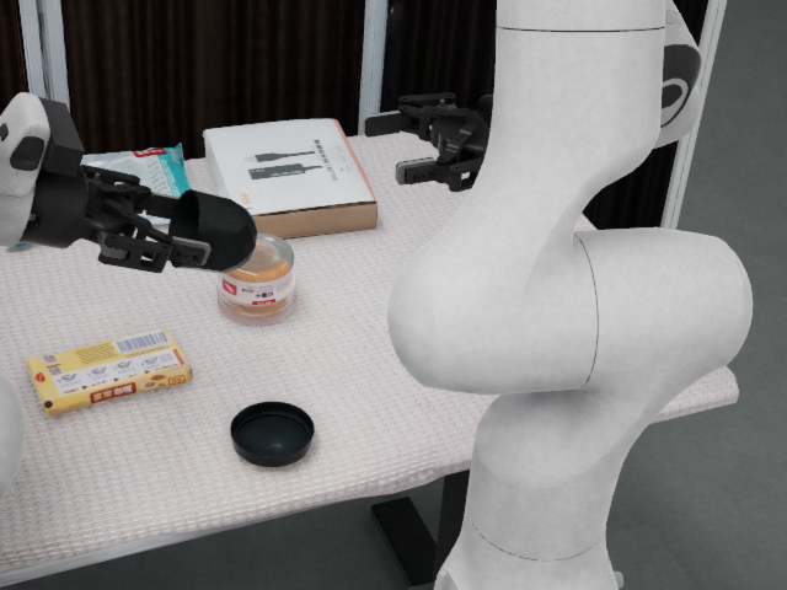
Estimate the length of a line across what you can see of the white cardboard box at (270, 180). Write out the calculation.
Actual span ≈ 18.4 cm
Edges: (216, 187), (363, 170)
Span in pixels = √((363 − 216)² + (187 − 170)²) = 148 px
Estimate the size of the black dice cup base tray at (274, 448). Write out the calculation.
Actual span ≈ 8.0 cm
Edges: (231, 435), (313, 435)
Span in pixels = 313 − 231 = 82 px
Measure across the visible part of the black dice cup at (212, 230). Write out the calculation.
Actual span ≈ 7.1 cm
Edges: (206, 271), (218, 196)
Span in pixels = √((218 − 206)² + (271 − 196)²) = 76 px
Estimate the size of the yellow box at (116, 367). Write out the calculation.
Actual span ≈ 15.1 cm
Edges: (34, 388), (180, 351)
Span in pixels = √((180 − 34)² + (388 − 351)²) = 151 px
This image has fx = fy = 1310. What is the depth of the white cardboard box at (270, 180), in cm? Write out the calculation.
Depth = focal length × actual span ÷ span in pixels = 1310 × 18.4 ÷ 148 = 162.9 cm
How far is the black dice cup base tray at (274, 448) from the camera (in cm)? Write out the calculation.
Depth = focal length × actual span ÷ span in pixels = 1310 × 8.0 ÷ 82 = 127.8 cm
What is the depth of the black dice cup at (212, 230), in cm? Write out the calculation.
Depth = focal length × actual span ÷ span in pixels = 1310 × 7.1 ÷ 76 = 122.4 cm
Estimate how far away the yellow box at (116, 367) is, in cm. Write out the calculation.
Depth = focal length × actual span ÷ span in pixels = 1310 × 15.1 ÷ 151 = 131.0 cm
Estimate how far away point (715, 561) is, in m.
2.117
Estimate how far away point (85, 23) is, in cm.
175.0
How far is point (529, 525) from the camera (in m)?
0.960
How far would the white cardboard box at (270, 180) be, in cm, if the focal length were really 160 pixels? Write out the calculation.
Depth = focal length × actual span ÷ span in pixels = 160 × 18.4 ÷ 148 = 19.9 cm
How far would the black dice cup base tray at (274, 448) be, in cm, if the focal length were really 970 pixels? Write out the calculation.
Depth = focal length × actual span ÷ span in pixels = 970 × 8.0 ÷ 82 = 94.6 cm
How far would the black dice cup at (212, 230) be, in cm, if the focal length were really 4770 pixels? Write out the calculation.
Depth = focal length × actual span ÷ span in pixels = 4770 × 7.1 ÷ 76 = 445.6 cm
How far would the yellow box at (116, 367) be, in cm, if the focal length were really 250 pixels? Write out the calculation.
Depth = focal length × actual span ÷ span in pixels = 250 × 15.1 ÷ 151 = 25.0 cm
